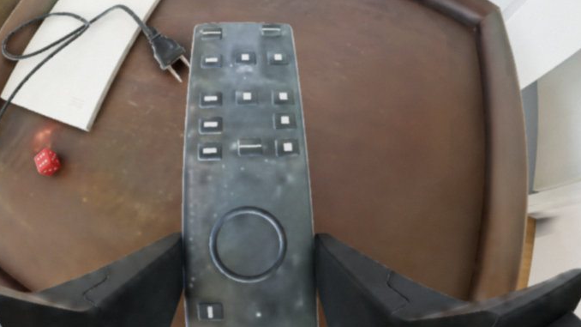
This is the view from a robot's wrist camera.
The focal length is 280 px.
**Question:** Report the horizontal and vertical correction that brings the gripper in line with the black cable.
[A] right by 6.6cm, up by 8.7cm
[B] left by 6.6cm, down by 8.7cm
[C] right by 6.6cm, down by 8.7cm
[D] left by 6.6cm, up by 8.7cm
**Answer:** [D] left by 6.6cm, up by 8.7cm

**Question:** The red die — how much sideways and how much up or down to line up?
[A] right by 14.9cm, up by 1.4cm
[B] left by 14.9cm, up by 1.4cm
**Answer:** [B] left by 14.9cm, up by 1.4cm

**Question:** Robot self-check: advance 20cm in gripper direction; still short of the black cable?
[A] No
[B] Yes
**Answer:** [A] No

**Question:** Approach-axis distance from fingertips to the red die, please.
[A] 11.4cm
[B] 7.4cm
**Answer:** [B] 7.4cm

